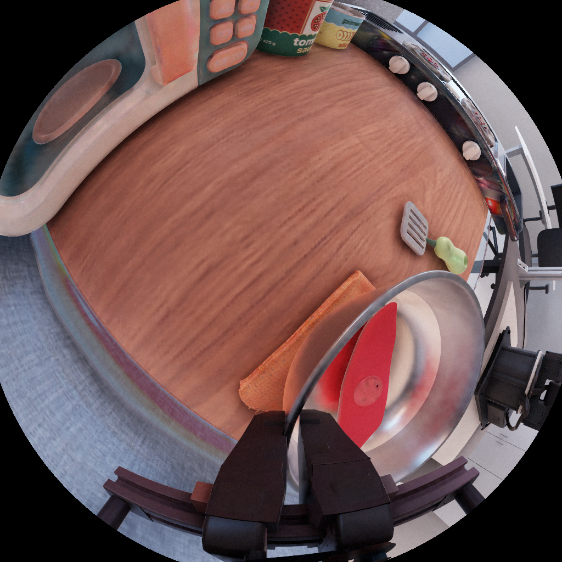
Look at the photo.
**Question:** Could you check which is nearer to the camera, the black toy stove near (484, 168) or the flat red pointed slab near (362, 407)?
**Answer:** The flat red pointed slab, I think.

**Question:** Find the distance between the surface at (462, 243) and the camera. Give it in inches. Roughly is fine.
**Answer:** 6 in or so.

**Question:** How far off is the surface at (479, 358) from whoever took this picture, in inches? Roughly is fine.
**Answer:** 3 in.

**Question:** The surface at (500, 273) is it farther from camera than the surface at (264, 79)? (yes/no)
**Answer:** Yes

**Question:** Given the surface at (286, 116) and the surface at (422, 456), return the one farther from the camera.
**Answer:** It's the surface at (286, 116).

